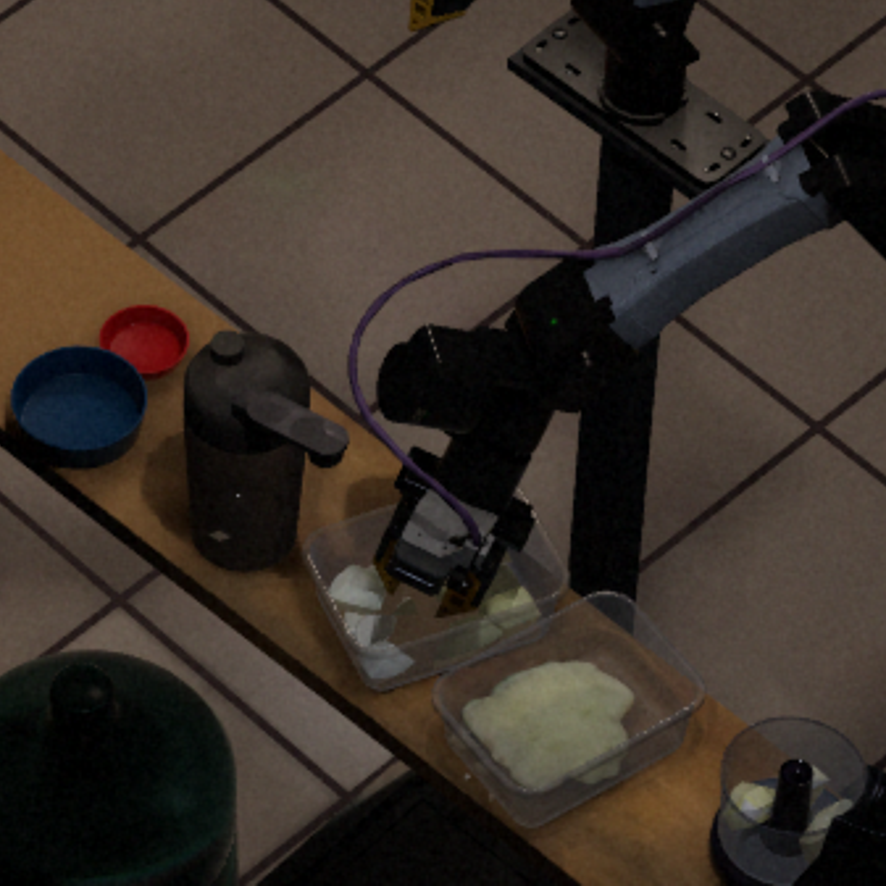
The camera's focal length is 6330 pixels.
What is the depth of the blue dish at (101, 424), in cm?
466.4
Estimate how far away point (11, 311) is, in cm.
475.9
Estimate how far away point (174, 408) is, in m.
4.697
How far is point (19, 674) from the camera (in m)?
5.445
